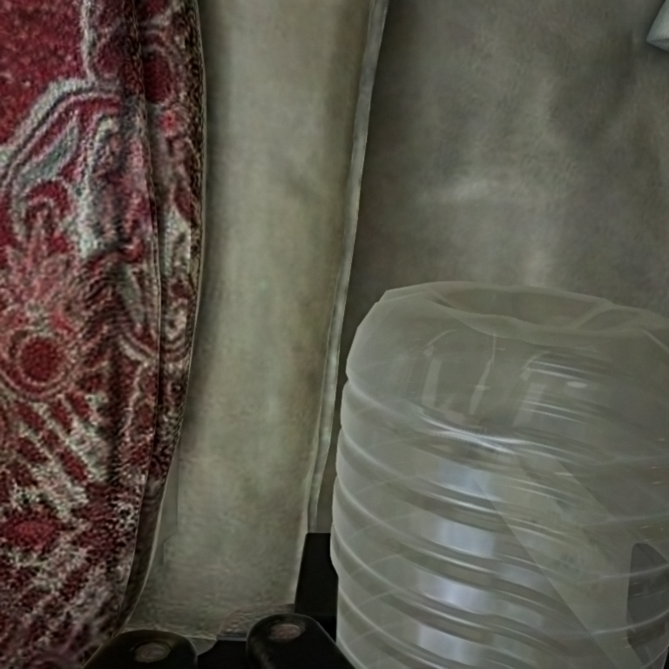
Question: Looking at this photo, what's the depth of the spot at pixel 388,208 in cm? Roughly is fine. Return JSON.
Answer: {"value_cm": 37}

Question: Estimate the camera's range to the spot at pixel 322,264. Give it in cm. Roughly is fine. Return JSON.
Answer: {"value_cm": 30}

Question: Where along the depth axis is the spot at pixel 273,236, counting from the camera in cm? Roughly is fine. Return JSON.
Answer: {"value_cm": 28}

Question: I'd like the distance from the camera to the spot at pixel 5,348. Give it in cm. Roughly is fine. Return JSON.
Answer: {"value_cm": 24}

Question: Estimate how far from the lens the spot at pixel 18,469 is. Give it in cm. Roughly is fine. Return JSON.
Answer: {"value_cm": 25}

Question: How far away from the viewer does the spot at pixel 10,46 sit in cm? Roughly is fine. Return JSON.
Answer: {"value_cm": 21}

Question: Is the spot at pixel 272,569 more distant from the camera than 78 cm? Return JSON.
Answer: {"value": false}

